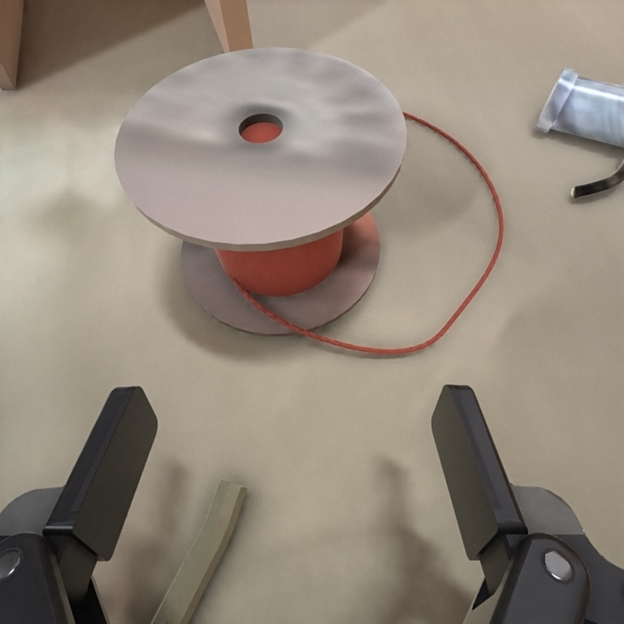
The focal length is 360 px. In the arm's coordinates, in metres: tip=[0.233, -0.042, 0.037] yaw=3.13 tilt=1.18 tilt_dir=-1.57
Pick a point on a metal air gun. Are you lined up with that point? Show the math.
Metal air gun: pixel (583, 97)
Going straight down, the gripper lands at: (303, 407)
Error right in the image ≈ 0.176 m
Error up in the image ≈ 0.188 m
Image right, in the arm's axes = (cos(yaw), sin(yaw)) = (cos(3.13), sin(3.13)) = (-1.000, 0.012)
Image up, in the arm's axes = (-sin(yaw), cos(yaw)) = (-0.012, -1.000)
Move = error right · image right + error up · image up = 0.176 · (-1.000, 0.012) + 0.188 · (-0.012, -1.000) = (-0.178, -0.186) m
New position = tip + move = (0.233, -0.042) + (-0.178, -0.186) = (0.055, -0.228) m
Length of the move = √((-0.178)² + (-0.186)²) = 0.257 m
Lined up (within 0.02 m)? 0.257 ≥ 0.02, so no
